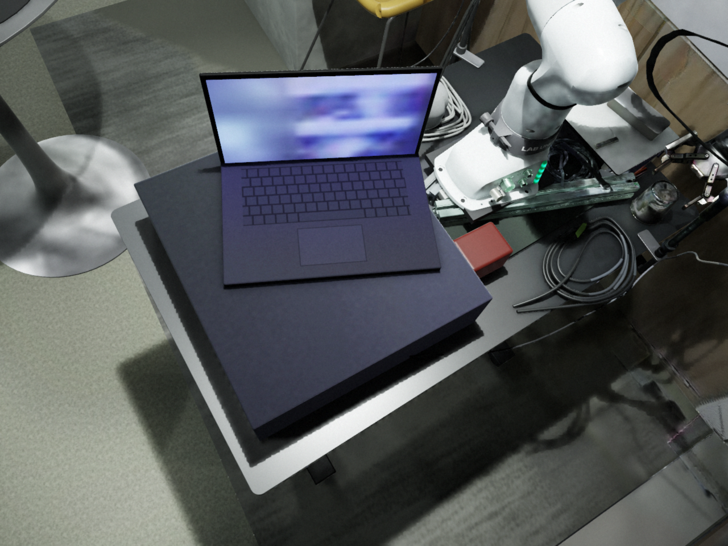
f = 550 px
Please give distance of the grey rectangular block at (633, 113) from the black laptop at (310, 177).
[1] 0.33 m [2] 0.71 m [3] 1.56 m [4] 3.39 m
2
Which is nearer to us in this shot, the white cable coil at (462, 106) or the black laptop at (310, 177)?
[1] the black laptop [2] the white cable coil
1
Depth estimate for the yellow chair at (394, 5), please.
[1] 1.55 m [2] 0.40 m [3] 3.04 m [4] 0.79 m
1
